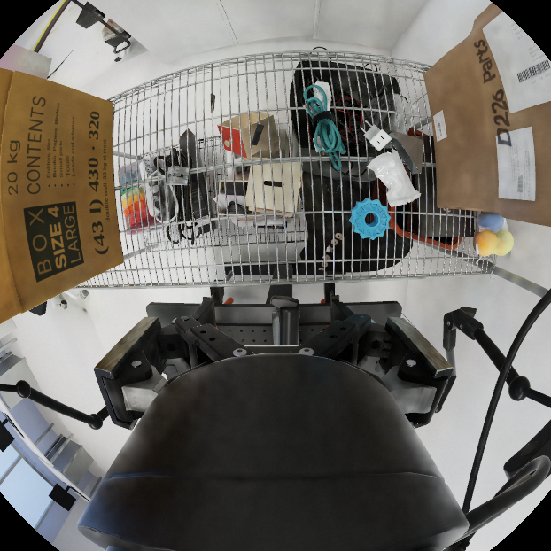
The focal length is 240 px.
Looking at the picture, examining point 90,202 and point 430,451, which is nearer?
point 90,202

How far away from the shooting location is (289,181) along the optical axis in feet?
2.12

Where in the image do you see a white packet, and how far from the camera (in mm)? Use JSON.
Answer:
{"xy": [397, 187], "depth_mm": 411}

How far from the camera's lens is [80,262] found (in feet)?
1.28

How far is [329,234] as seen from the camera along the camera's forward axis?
804 millimetres

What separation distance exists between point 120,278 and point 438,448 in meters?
1.99

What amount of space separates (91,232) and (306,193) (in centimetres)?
66.3

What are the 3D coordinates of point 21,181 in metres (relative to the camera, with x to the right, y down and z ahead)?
(-0.435, -0.162, 0.222)

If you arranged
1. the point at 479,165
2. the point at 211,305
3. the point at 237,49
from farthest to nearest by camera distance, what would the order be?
the point at 237,49
the point at 479,165
the point at 211,305

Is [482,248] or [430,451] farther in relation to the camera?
[430,451]

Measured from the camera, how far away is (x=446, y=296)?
0.82m

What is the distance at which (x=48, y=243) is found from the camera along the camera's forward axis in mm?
304

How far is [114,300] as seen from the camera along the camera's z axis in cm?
138.9

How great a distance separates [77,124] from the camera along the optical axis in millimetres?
322

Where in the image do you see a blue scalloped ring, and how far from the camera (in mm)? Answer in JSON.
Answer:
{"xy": [381, 211], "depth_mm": 427}

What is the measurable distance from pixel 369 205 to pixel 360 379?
446 mm

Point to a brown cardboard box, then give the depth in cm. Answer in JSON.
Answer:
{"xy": [70, 169], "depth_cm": 33.6}

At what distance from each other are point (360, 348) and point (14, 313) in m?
0.48

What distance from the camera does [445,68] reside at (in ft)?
0.86

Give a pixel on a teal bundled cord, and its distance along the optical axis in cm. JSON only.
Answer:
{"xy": [327, 141], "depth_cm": 39.9}

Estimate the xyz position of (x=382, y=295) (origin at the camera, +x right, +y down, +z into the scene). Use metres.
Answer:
(0.589, 0.110, 1.238)
